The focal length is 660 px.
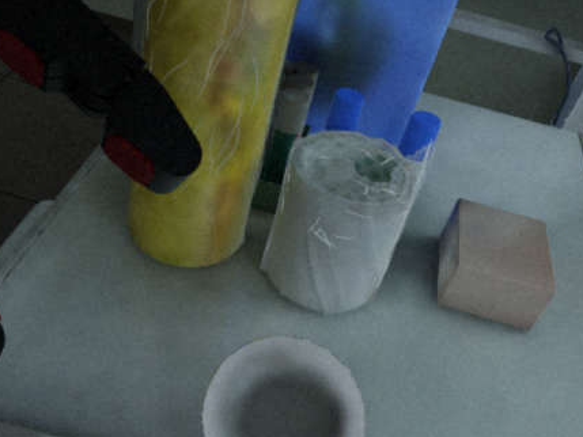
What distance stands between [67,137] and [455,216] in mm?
1849

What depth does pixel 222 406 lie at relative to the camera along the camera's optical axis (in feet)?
1.278

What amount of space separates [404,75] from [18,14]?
38.5cm

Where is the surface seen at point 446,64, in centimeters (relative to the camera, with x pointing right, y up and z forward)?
(23.6, 23.5, 104.8)

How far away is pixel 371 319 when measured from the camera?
1.699 ft

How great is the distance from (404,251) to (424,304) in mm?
62

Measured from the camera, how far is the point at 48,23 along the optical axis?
0.314 meters

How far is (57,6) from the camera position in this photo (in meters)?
0.317

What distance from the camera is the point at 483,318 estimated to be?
0.546m

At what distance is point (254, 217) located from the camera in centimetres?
58.3

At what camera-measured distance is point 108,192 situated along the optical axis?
22.38 inches

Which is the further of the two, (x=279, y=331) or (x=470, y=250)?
(x=470, y=250)

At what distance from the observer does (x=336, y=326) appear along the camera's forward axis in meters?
0.504

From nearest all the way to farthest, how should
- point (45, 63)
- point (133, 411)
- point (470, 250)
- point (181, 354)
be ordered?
point (45, 63), point (133, 411), point (181, 354), point (470, 250)

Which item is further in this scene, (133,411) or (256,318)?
(256,318)

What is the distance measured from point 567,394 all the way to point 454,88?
25.95 inches

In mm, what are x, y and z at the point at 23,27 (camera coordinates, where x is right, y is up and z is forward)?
(-126, 90, 309)
